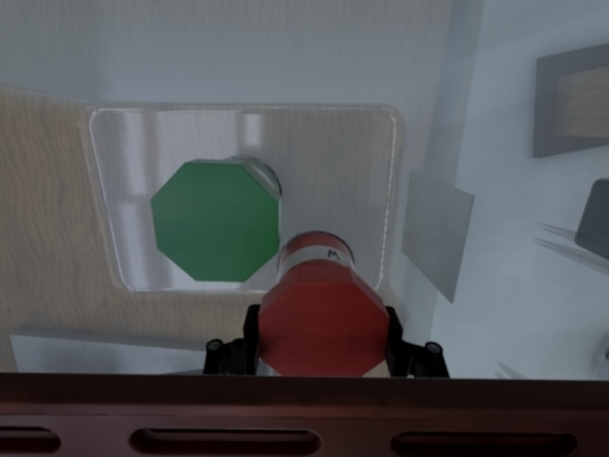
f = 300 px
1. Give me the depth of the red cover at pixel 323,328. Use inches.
Roughly 5.5 in.
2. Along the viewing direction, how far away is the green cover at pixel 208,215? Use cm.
Close to 14.3 cm.
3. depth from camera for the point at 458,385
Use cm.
6.2 cm or so.
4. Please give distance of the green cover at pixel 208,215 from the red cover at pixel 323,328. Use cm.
About 7.5 cm, straight-line.
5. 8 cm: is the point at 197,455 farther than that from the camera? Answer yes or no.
No.
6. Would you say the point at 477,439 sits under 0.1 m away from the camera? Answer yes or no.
Yes.
